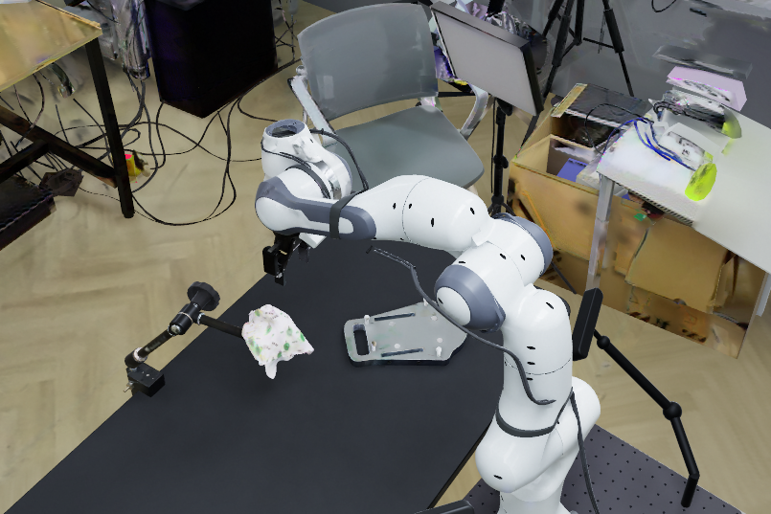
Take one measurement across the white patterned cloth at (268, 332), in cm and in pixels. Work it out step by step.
Real span ≈ 12.5 cm
Edge pixels: (252, 310), (288, 359)
Span in pixels = sqrt((288 - 252)^2 + (359 - 310)^2) = 61 px
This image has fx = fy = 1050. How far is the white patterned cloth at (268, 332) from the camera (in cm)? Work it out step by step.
Distance = focal length * real span / span in pixels = 1050 * 12.5 / 61 = 215.2 cm
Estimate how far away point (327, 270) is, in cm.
259.7
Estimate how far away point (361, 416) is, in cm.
226.8
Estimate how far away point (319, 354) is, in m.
2.39
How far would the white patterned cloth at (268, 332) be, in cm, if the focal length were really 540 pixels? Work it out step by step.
Distance = focal length * real span / span in pixels = 540 * 12.5 / 61 = 110.7 cm
